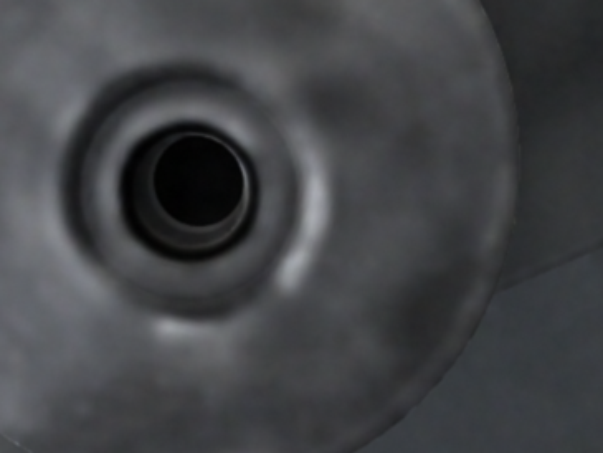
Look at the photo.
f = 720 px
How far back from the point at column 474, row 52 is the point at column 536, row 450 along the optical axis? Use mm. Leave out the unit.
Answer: 656
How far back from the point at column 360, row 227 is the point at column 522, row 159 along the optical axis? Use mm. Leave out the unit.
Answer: 42
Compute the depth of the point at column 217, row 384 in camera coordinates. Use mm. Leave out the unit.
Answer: 110
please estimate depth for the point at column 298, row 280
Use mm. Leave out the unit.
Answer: 109
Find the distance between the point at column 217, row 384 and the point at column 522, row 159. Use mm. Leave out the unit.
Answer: 80
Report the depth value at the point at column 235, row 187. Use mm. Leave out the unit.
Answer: 146
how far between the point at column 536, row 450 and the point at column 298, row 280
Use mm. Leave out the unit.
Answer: 736
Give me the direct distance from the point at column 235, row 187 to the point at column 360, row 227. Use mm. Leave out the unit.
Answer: 45
